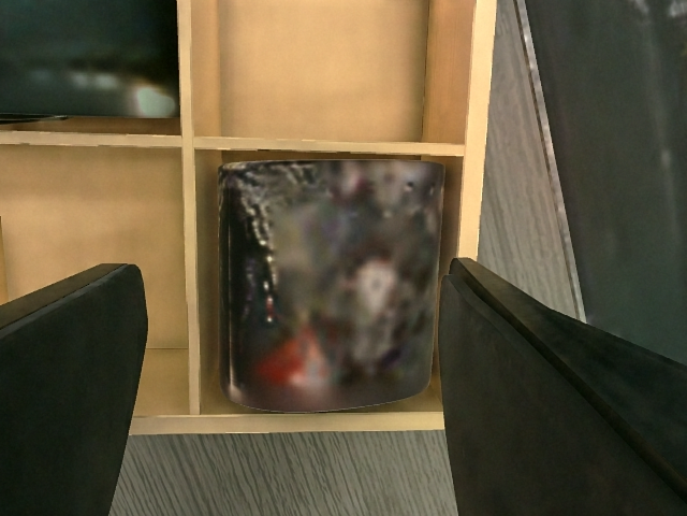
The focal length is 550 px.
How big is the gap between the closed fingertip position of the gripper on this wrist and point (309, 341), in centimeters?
5.0

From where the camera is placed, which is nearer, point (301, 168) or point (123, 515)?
point (301, 168)

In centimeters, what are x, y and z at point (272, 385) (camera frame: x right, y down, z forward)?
(-1.9, 3.4, 14.8)

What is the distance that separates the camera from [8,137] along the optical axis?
0.446ft

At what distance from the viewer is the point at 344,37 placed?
18.5 centimetres

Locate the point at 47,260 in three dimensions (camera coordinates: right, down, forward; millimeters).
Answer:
(-103, 1, 192)

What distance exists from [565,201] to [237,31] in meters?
0.13

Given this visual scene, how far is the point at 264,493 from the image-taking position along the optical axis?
224 millimetres

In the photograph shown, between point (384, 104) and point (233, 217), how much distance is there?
0.07 metres

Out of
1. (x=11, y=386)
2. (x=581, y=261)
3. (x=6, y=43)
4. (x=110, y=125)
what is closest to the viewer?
(x=11, y=386)

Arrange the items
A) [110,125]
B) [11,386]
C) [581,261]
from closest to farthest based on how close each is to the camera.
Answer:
[11,386] → [110,125] → [581,261]

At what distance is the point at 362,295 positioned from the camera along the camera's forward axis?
0.15m

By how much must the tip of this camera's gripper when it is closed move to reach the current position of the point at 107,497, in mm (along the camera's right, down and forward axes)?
(-25, 15, -18)

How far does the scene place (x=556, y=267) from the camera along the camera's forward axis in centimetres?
21.4

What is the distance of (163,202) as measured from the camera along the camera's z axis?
0.19 meters

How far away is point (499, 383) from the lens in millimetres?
62

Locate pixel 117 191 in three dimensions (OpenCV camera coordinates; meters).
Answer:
(-0.078, -0.023, 0.190)

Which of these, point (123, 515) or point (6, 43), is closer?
point (6, 43)

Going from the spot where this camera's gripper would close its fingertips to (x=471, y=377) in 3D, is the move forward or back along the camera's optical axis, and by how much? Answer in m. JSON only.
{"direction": "back", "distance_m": 0.023}

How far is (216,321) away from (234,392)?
3.4cm

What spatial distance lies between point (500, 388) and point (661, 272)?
186mm

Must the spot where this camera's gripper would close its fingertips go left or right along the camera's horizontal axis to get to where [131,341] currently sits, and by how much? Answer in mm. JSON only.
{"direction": "left", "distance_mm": 25}

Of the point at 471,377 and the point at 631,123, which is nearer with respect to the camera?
the point at 471,377

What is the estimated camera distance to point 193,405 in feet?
0.50

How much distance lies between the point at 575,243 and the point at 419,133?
0.243 ft

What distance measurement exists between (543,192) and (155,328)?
15.2 cm

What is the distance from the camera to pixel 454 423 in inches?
3.18
